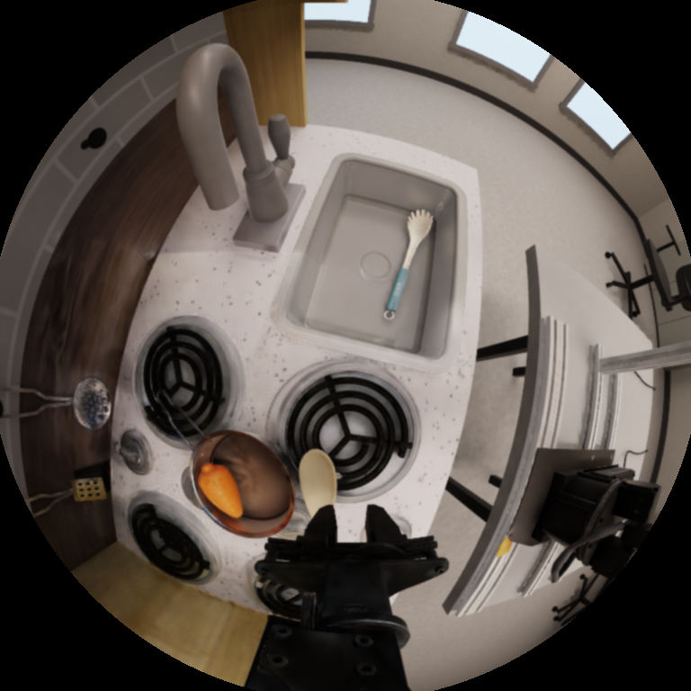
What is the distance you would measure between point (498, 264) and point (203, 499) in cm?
125.8

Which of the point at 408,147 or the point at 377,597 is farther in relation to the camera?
the point at 408,147

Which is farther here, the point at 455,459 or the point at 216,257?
the point at 455,459

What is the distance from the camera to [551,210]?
107.9 cm

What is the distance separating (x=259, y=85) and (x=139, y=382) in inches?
16.44

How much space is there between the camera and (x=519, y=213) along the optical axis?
1027mm

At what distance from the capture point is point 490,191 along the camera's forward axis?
40.66 inches

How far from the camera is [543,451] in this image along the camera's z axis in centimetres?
18.7

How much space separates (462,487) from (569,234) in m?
1.74

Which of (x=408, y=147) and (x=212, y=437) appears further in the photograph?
(x=408, y=147)

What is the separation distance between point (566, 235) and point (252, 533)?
201.8 centimetres

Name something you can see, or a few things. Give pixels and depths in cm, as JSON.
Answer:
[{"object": "metal pot", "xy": [252, 456], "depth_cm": 19.0}, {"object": "orange toy food", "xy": [228, 496], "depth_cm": 16.1}, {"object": "stove knob", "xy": [130, 457], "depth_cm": 16.9}, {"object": "teal-handled utensil", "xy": [422, 229], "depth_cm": 32.3}, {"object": "tap spout", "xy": [197, 141], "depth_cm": 6.5}, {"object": "tap lever", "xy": [281, 124], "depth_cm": 15.4}]

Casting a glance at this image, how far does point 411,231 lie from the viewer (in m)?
0.32

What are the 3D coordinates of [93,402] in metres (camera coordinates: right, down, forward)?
(-0.255, 0.058, 0.149)

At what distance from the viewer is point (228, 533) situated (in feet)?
0.60

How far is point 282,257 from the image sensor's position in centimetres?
23.3

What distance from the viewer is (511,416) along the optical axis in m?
0.84

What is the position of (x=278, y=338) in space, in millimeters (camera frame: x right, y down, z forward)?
(-62, -6, 220)
